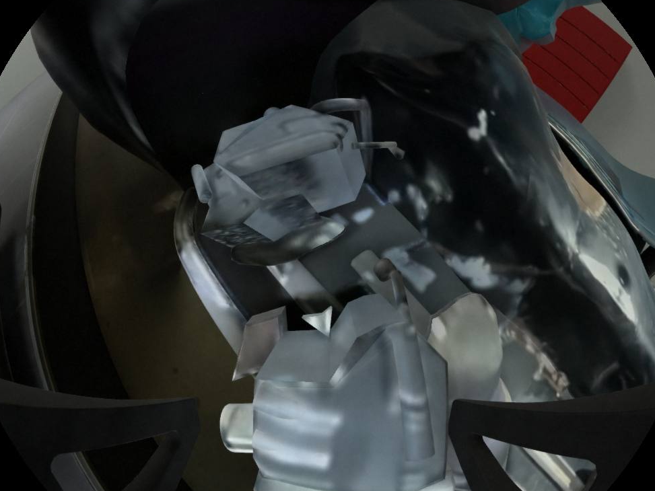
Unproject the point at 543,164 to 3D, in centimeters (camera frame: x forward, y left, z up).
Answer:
(10.4, -12.4, 4.7)

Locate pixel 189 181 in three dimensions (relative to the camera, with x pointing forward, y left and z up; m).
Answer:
(0.175, 0.107, 0.050)

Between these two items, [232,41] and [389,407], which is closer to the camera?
[389,407]

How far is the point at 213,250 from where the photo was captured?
166mm

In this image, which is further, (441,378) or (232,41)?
(232,41)

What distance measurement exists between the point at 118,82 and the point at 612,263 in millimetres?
301

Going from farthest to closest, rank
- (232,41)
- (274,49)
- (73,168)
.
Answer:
(73,168), (274,49), (232,41)

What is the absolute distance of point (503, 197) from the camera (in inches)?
4.62

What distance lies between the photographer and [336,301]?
15.1 centimetres

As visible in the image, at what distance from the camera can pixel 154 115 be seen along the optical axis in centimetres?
9.8

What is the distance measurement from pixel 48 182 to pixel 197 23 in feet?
2.029

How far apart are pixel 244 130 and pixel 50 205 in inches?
22.67

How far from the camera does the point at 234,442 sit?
7.6 centimetres

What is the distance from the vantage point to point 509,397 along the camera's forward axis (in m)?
0.098

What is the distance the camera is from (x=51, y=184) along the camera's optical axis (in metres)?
0.321

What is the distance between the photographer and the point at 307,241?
151mm

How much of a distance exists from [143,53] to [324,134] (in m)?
0.090
